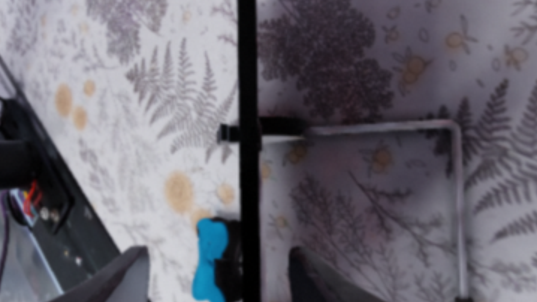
Question: Along the approach vector, what's the offset from the TCP to the whiteboard at column 250, row 81? Use centimeters.
Answer: 2.5cm.

Question: How close are the fingertips to the point at column 220, row 50, distance-wise?
[1] 26.3cm
[2] 42.8cm
[3] 69.5cm
[4] 16.2cm
Answer: [1] 26.3cm

Question: To grab the point at column 166, row 150, do I steer left or right?
[1] left
[2] right
Answer: [1] left

Question: How far must the arm move sideways so the gripper is aligned with the whiteboard at column 250, row 81? Use centimeters.
Answer: Right: 1.0cm.

Question: if the hand moves 17cm straight ahead, does it still fall short of the point at column 166, row 150
[1] No
[2] Yes
Answer: [2] Yes

